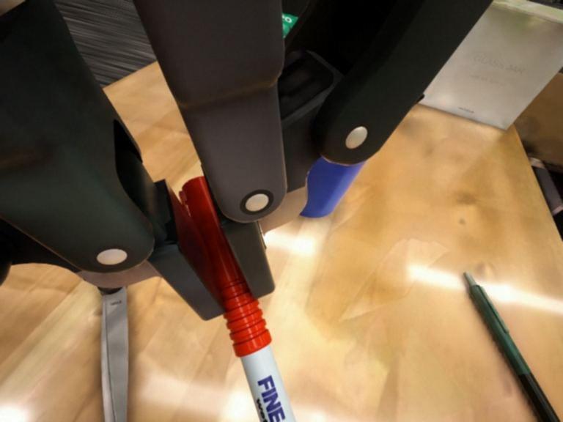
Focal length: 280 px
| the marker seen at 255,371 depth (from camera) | 3.0 in |
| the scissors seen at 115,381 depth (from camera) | 6.4 in |
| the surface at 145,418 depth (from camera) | 6.4 in |
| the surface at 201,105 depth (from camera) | 1.2 in |
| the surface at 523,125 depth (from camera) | 35.7 in |
